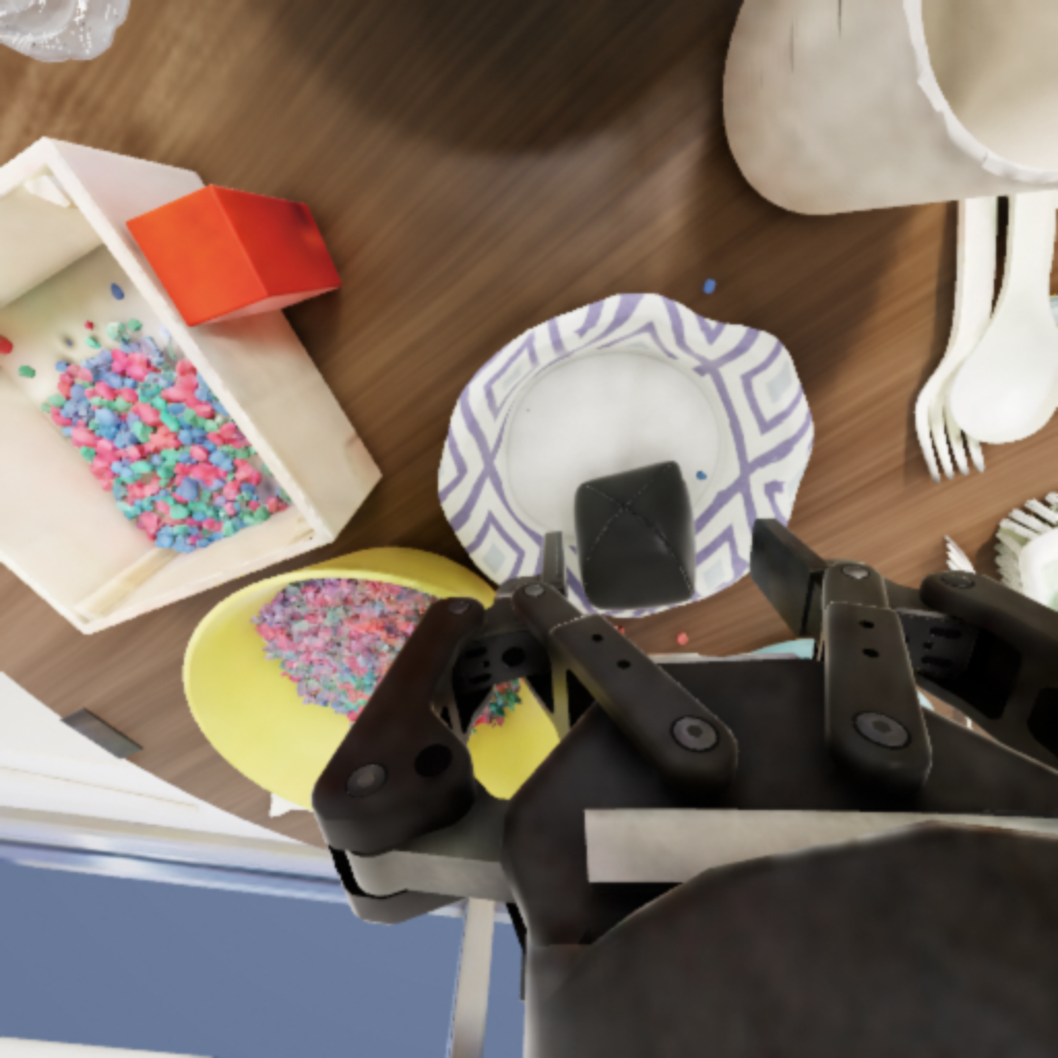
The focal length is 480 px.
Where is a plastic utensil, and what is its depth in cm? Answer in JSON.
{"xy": [976, 255], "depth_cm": 17.2}
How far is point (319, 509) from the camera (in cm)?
17.8
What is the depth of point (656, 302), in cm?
16.4
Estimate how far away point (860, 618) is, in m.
0.09
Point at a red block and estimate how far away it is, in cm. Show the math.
Location: (209, 257)
Edges: (204, 186), (259, 311)
Size in pixels = √((259 − 204)² + (311 − 186)²) = 137 px
True size ≈ 3.9 cm
Depth = focal length × true size ÷ size in pixels = 480 × 3.9 ÷ 137 = 13.7 cm
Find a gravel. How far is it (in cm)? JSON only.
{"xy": [131, 465], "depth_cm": 22.2}
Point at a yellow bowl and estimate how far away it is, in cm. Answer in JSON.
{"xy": [246, 734], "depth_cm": 24.9}
